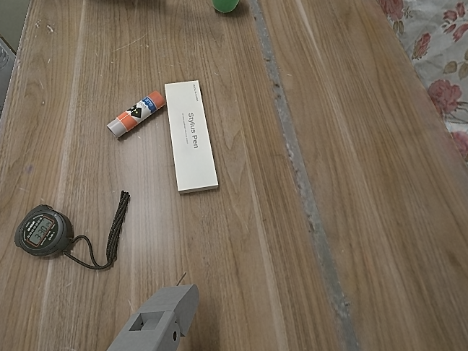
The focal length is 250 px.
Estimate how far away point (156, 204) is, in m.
0.363
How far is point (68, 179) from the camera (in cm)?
37.4
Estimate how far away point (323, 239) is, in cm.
35.0
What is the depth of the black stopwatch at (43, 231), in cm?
32.9
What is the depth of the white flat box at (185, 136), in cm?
39.2
